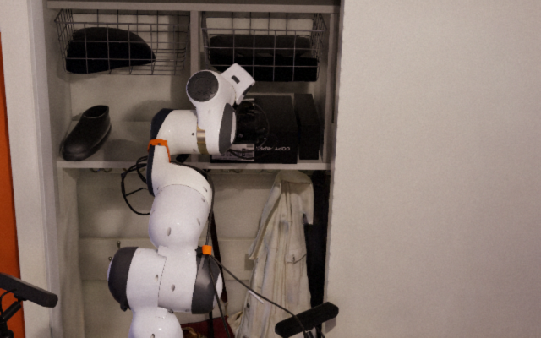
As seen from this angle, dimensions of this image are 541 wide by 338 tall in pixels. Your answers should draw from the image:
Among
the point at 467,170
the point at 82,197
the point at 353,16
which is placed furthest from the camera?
the point at 82,197

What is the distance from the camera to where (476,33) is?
2.075 meters

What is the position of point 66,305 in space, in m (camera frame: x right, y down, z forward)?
(-0.560, 0.375, 2.636)

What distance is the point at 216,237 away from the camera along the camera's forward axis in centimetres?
286.3

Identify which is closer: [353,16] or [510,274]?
[353,16]

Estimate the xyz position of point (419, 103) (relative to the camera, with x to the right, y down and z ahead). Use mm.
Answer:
(331, -145, 2132)

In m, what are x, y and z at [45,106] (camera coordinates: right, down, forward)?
(-0.506, -0.139, 2.156)

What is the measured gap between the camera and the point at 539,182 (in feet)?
7.288

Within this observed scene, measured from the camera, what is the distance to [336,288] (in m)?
2.309

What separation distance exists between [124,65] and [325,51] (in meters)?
0.512

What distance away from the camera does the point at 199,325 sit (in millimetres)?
2991

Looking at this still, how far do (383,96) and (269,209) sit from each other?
74.5 centimetres

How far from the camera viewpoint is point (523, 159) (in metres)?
2.197

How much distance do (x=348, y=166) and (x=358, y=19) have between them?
34.1 cm

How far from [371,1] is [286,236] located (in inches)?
37.76

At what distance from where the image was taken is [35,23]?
2.040 m

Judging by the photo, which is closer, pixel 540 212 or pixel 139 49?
pixel 540 212

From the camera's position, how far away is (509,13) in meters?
2.060

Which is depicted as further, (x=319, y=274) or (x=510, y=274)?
(x=319, y=274)

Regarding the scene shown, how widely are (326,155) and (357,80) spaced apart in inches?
16.68

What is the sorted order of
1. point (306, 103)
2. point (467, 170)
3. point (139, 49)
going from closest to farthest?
point (467, 170)
point (139, 49)
point (306, 103)

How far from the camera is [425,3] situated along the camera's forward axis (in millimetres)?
2044

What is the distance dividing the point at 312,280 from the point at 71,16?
40.94 inches
